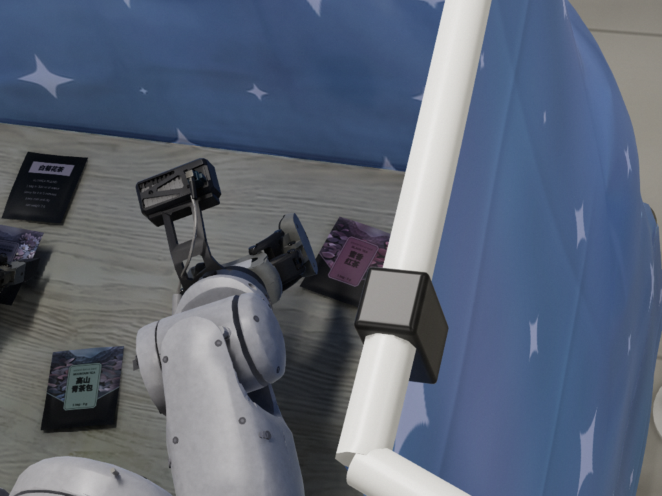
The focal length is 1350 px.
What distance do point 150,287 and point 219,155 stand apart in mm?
172

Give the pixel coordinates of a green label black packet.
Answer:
(85, 378)

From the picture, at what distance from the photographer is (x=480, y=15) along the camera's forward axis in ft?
1.826

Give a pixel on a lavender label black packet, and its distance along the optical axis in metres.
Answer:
[27, 197], 1.518 metres

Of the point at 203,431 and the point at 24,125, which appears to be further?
the point at 24,125

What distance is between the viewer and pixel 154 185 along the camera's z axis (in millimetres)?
1162

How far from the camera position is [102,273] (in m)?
1.448

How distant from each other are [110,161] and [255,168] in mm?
176

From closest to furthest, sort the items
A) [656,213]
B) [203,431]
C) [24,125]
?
[203,431] → [24,125] → [656,213]

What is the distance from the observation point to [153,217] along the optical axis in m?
1.160

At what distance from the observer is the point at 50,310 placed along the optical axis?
1.440 m

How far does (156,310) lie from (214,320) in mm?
400

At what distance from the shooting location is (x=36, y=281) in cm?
146.4

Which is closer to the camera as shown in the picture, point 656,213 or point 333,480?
point 333,480

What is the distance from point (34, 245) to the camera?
1.447 metres

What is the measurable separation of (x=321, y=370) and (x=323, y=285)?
93mm

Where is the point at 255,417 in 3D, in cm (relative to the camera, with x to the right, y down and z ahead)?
(-5.5, 12.3, 97.9)

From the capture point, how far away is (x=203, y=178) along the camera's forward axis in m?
1.142

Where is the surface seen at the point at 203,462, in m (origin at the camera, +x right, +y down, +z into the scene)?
(-0.092, 0.154, 0.971)
